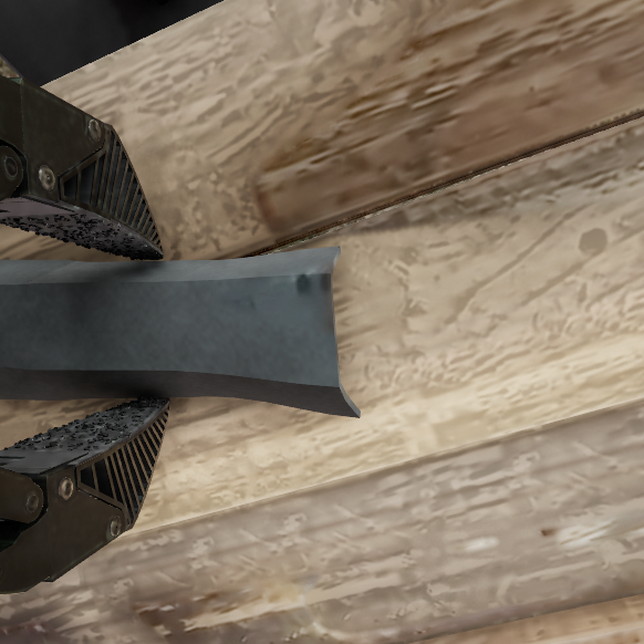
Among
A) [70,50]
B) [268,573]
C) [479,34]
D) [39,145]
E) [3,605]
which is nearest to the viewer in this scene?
[39,145]

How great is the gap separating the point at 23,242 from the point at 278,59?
0.113m

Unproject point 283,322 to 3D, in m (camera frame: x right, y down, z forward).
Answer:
(-0.010, 0.000, 0.159)

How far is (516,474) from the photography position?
19.7 centimetres

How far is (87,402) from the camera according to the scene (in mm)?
213

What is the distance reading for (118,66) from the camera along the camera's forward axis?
19.8 cm

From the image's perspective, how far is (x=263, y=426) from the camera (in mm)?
204

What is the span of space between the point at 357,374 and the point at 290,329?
0.045 meters

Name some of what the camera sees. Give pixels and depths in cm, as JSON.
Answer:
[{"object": "dark grey sheet", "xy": [182, 317], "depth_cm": 17.0}]

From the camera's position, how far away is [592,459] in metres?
0.192

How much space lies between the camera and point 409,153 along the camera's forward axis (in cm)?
18.7

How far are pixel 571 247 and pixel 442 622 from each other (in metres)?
0.146

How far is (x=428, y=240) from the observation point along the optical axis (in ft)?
0.594

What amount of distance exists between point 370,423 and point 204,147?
0.109 m

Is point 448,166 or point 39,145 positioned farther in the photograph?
point 448,166

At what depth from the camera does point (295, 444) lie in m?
0.204

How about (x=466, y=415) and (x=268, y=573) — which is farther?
(x=268, y=573)

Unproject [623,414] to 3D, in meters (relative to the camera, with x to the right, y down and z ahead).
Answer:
(0.101, 0.031, 0.188)
